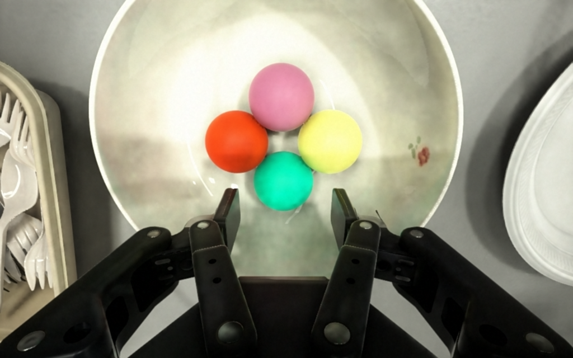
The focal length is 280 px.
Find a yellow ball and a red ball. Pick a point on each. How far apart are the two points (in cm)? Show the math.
Yellow ball: pixel (334, 147), depth: about 16.0 cm
Red ball: pixel (231, 138), depth: about 16.1 cm
Gap in the image plane: about 5.9 cm
Depth gap = 16.1 - 16.0 = 0.1 cm
Straight-line distance = sqrt(gap in the image plane^2 + depth gap^2) = sqrt(5.9^2 + 0.1^2) = 5.9 cm
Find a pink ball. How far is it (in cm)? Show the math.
Location: (275, 89)
Edge pixels: (257, 73), (305, 121)
Apparent size = sqrt((305 - 257)^2 + (121 - 73)^2) = 68 px
Actual size: about 3.8 cm
Depth = focal length * actual size / apparent size = 280 * 3.8 / 68 = 15.6 cm
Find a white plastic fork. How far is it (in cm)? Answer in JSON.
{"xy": [10, 265], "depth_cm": 22.4}
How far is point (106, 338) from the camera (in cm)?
7.3
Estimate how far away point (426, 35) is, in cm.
12.2
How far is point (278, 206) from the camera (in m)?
0.179
